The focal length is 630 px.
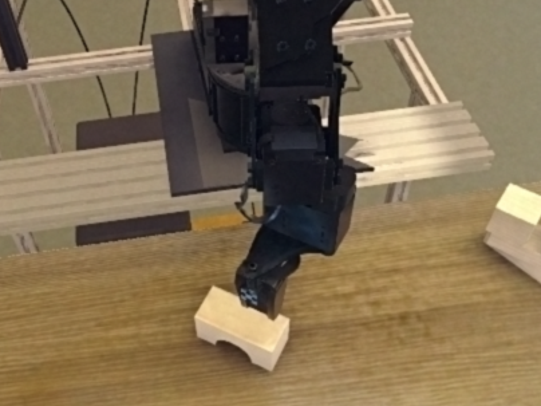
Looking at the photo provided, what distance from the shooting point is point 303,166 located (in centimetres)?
31.0

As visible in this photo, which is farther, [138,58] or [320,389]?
[138,58]

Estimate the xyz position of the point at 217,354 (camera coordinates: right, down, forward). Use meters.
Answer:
(-0.039, 0.112, 0.471)

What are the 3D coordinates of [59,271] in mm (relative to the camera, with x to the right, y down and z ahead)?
(-175, 57, 514)

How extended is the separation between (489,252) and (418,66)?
273 mm

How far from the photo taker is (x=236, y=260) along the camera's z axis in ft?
1.73

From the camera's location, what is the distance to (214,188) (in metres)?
0.56

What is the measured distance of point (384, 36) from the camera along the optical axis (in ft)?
2.46

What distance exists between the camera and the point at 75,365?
0.46m

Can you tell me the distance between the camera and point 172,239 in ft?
1.77

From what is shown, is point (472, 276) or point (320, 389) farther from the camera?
point (472, 276)

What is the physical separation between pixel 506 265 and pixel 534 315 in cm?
4.6

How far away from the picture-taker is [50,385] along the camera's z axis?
1.476 feet

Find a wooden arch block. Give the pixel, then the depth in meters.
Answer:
[253,331], 0.450 meters

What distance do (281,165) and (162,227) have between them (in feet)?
1.89

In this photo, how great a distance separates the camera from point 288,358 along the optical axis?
471 mm

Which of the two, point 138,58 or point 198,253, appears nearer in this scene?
point 198,253

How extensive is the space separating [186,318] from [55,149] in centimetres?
66.7
